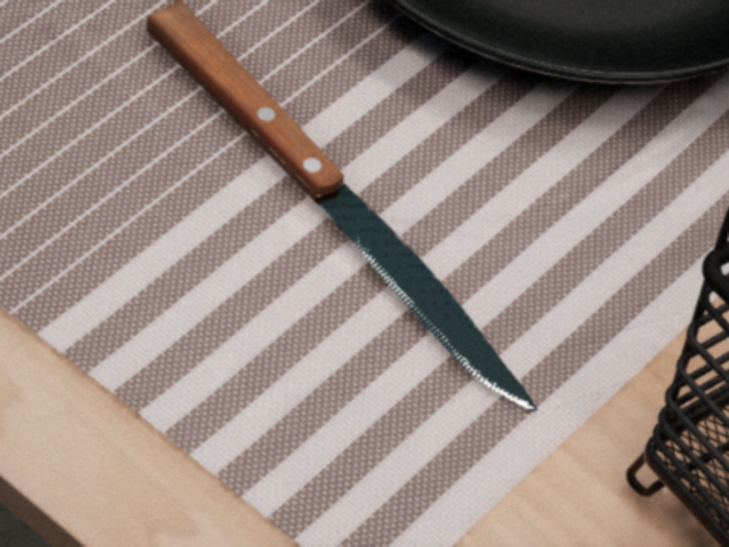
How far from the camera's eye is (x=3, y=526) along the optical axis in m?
1.586

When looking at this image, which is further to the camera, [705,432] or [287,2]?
[287,2]

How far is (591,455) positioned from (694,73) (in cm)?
15.5

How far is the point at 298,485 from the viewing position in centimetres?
90.5

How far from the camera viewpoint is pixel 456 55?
102.8 cm

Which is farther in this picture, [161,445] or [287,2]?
[287,2]

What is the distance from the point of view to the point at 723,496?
85.7 centimetres

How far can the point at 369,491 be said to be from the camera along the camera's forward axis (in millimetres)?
906

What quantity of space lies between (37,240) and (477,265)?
5.92 inches

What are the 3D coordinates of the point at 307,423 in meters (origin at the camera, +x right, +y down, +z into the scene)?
(-0.019, 0.049, 0.920)

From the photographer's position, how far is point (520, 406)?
3.065 ft

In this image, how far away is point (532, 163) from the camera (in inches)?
39.38

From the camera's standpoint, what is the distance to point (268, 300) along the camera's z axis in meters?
0.949

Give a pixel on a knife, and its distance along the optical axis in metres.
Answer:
[322,186], 0.969 metres

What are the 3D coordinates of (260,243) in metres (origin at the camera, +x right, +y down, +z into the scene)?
(-0.035, -0.010, 0.963)

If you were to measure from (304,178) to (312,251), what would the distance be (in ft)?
0.090
